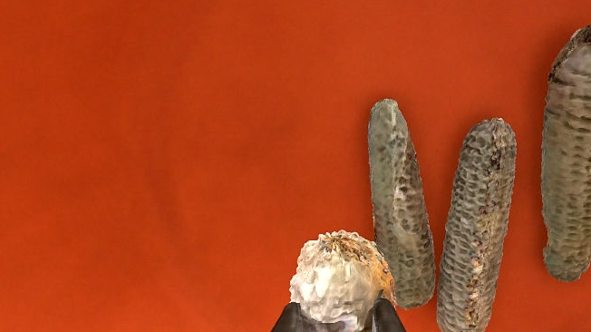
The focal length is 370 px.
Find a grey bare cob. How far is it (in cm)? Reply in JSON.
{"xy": [387, 139], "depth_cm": 16.3}
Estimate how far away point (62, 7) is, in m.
0.12
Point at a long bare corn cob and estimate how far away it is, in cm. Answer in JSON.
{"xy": [571, 169], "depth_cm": 15.7}
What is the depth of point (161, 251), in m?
0.21
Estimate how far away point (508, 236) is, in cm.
20.3
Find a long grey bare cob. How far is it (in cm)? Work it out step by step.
Pixel: (472, 277)
Opposite edges: (445, 226), (504, 236)
Span in pixels = √((504 − 445)² + (236 − 226)²) = 60 px
Physical span ≈ 2.8 cm
Depth = focal length × physical span ÷ span in pixels = 370 × 2.8 ÷ 60 = 17.3 cm
